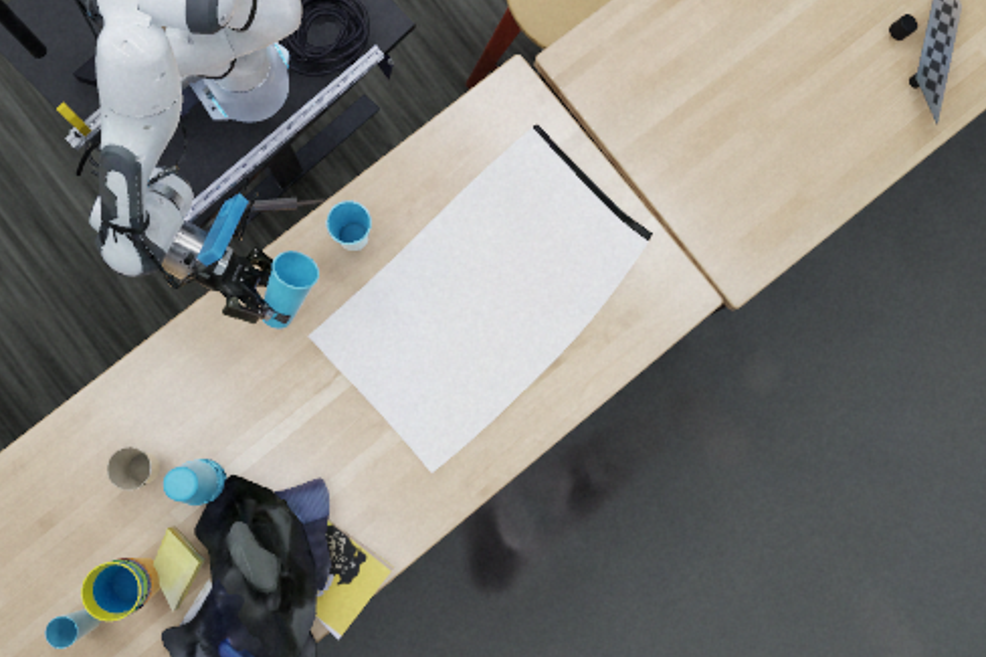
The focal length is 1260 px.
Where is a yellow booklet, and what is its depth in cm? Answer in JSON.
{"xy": [346, 589], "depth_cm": 220.1}
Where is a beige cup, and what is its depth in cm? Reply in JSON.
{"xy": [134, 465], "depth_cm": 219.8}
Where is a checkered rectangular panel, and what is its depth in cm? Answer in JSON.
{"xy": [946, 27], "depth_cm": 241.0}
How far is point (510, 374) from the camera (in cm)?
227.6
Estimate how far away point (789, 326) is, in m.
3.360
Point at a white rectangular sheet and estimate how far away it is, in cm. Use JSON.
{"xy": [403, 328], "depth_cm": 226.9}
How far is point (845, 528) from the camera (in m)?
3.308
